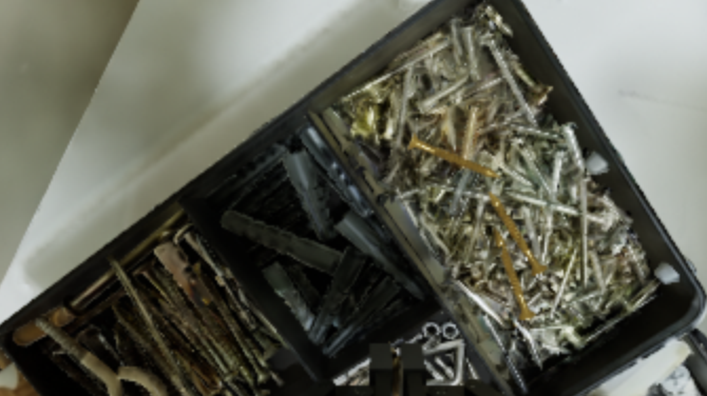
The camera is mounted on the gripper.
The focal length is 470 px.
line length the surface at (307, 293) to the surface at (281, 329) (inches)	0.8
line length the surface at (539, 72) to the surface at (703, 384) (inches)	7.1
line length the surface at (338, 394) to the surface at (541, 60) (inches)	5.1
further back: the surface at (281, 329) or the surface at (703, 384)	surface at (703, 384)
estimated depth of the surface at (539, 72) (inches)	6.8
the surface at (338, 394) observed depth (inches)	4.8
